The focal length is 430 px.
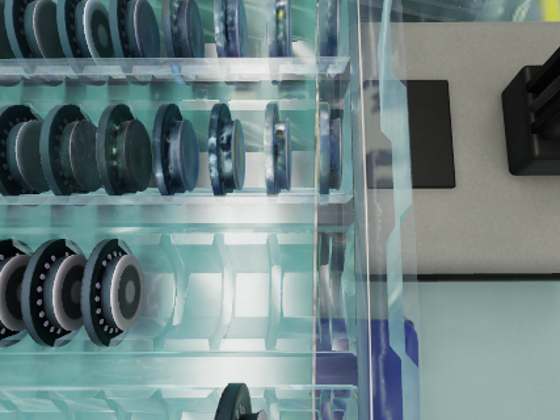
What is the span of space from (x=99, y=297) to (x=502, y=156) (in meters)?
0.735

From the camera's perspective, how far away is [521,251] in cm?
68.0

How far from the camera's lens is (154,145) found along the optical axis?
0.516 feet

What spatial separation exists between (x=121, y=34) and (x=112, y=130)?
39 millimetres

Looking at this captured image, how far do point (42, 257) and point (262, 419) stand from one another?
104 millimetres

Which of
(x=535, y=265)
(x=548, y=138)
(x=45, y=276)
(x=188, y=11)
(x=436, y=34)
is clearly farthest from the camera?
(x=436, y=34)

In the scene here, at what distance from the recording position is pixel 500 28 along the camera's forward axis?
2.583 feet

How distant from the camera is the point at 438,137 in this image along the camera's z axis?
733 millimetres

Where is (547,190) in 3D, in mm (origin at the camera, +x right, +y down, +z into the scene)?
(453, -31, 702)

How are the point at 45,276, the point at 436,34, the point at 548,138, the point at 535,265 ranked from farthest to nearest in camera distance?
the point at 436,34
the point at 535,265
the point at 548,138
the point at 45,276

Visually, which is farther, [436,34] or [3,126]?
[436,34]

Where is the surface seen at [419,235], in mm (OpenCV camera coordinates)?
(233, 44, 698)

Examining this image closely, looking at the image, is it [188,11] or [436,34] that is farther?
[436,34]

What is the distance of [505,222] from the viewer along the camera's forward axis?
2.274ft

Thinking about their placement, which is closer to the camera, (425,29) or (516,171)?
(516,171)

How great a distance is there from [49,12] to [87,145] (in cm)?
6.1

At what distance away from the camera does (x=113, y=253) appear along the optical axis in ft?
0.537

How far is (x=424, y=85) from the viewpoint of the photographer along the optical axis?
0.759 metres

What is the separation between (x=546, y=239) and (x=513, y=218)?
0.062 meters

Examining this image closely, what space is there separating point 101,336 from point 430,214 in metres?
0.639

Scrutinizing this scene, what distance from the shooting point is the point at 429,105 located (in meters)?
0.749

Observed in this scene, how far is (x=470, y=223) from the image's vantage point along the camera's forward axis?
0.697 metres

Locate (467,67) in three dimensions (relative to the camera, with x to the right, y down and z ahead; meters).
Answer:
(0.339, -0.252, 0.771)
